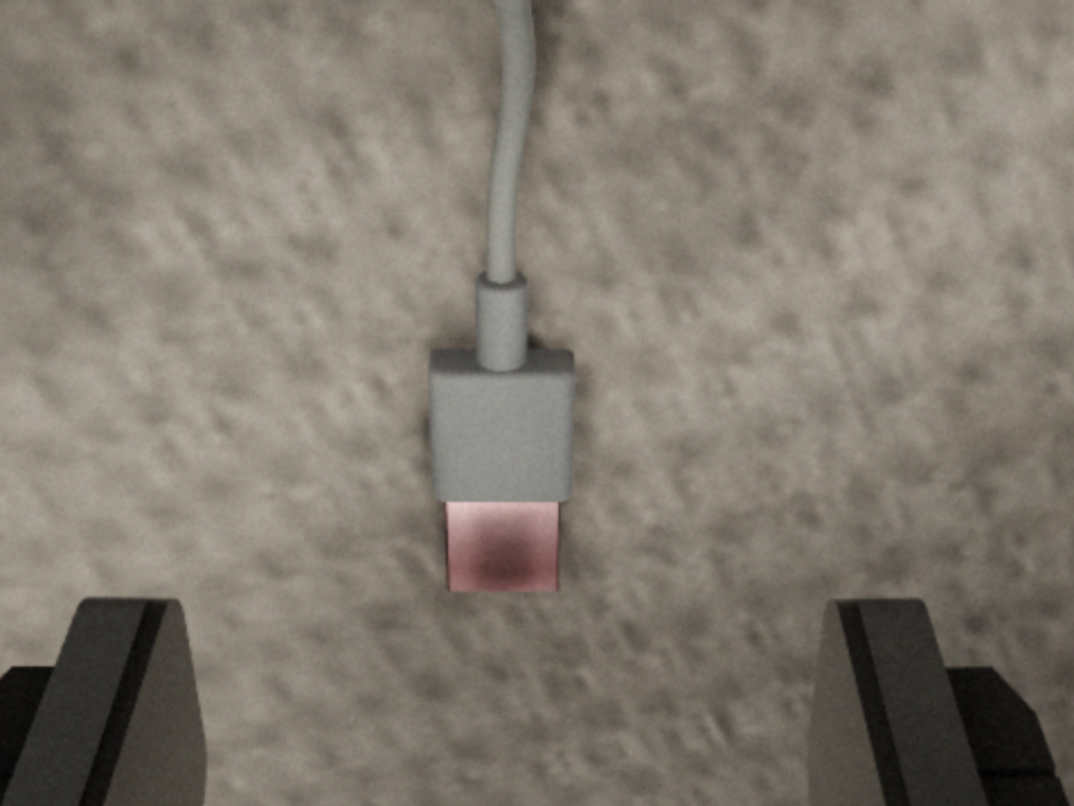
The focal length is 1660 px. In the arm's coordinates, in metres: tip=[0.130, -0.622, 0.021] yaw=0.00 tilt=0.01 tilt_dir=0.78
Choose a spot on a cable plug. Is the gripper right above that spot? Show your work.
Cable plug: at (514, 417)
Where the gripper would land: (510, 423)
Gap right in the picture ≈ 0.000 m
Gap up in the picture ≈ 0.001 m
Picture right, in the arm's axes = (cos(yaw), sin(yaw)) = (cos(0.00), sin(0.00)) = (1.000, 0.000)
Picture up, in the arm's axes = (-sin(yaw), cos(yaw)) = (0.000, 1.000)
Move = gap right × picture right + gap up × picture up = 0.000 × (1.000, 0.000) + 0.001 × (0.000, 1.000) = (0.000, 0.001) m
Target = tip + move = (0.130, -0.622) + (0.000, 0.001) = (0.130, -0.621) m
Distance to move = √(0.000² + 0.001²) = 0.001 m
Lined up (within 0.02 m)? 0.001 < 0.02, so yes
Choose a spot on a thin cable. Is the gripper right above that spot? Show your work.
Thin cable: at (521, 34)
Where the gripper would land: (510, 423)
Gap right in the picture ≈ 0.001 m
Gap up in the picture ≈ 0.040 m
Picture right, in the arm's axes = (cos(yaw), sin(yaw)) = (cos(0.00), sin(0.00)) = (1.000, 0.000)
Picture up, in the arm's axes = (-sin(yaw), cos(yaw)) = (0.000, 1.000)
Move = gap right × picture right + gap up × picture up = 0.001 × (1.000, 0.000) + 0.040 × (0.000, 1.000) = (0.001, 0.040) m
Target = tip + move = (0.130, -0.622) + (0.001, 0.040) = (0.131, -0.582) m
Distance to move = √(0.001² + 0.040²) = 0.040 m
Lined up (within 0.02 m)? 0.040 ≥ 0.02, so no
